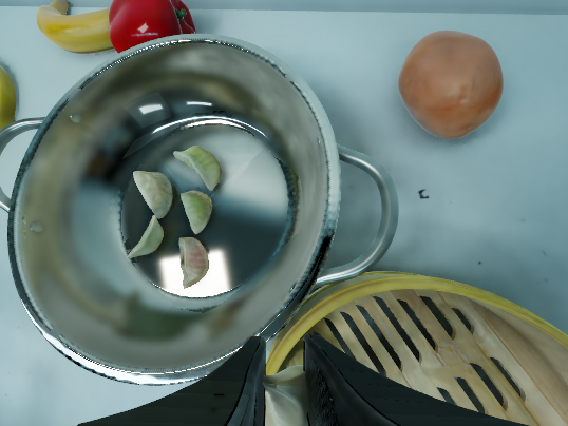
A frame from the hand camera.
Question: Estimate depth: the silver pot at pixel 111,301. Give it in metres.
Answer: About 0.195 m

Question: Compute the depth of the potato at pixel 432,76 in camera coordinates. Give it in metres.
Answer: About 0.185 m

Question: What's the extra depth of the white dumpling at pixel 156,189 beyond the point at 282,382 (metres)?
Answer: About 0.153 m

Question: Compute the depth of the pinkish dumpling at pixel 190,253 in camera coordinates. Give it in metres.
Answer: About 0.208 m

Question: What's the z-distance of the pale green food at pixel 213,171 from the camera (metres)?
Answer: About 0.226 m

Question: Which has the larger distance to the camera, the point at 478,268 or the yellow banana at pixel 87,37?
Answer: The yellow banana at pixel 87,37

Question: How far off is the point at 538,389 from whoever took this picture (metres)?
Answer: About 0.153 m

